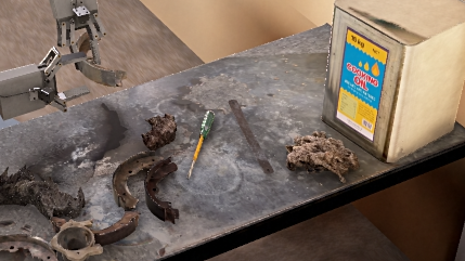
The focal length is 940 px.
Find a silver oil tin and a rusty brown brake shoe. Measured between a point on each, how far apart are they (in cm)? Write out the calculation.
Silver oil tin: at (395, 75), depth ≈ 207.2 cm
Rusty brown brake shoe: at (156, 172), depth ≈ 220.8 cm
Difference in the image plane ≈ 56.4 cm
Depth difference = 220.8 − 207.2 = 13.6 cm
Total distance = √(difference in the image plane² + depth difference²) = √(56.4² + 13.6²) = 58.0 cm
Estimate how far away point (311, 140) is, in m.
2.23
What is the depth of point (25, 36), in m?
3.74
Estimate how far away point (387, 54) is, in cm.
206.7
